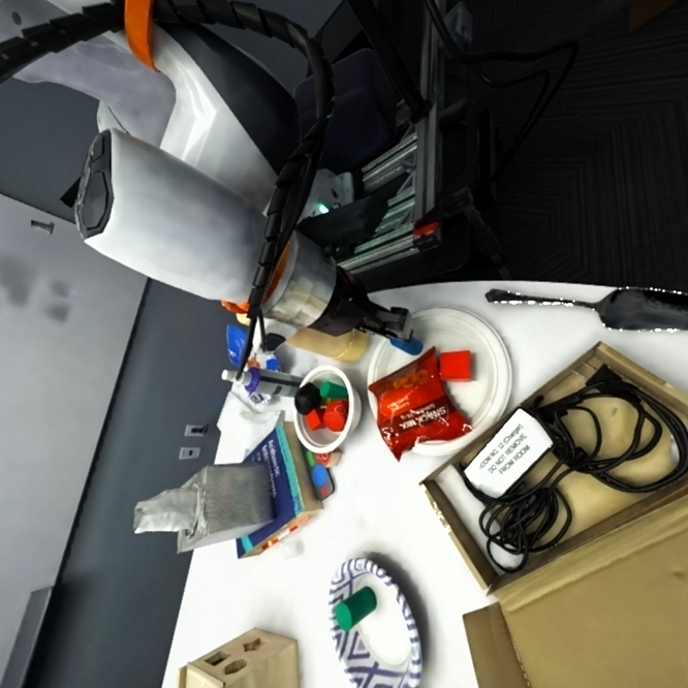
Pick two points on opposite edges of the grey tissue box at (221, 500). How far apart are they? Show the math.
Physical span ~ 15.1 cm
Endpoints: (216, 464), (227, 540)
Apparent span = sqrt((227 - 216)**2 + (540 - 464)**2) = 77 px
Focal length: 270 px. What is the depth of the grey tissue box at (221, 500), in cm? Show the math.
Distance = focal length * physical span / apparent span = 270 * 15.1 / 77 = 52.9 cm
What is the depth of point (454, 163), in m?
0.483
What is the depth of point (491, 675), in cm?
22.6
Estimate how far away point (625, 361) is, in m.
0.249
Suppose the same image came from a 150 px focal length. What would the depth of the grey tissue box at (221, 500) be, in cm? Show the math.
Distance = focal length * physical span / apparent span = 150 * 15.1 / 77 = 29.4 cm
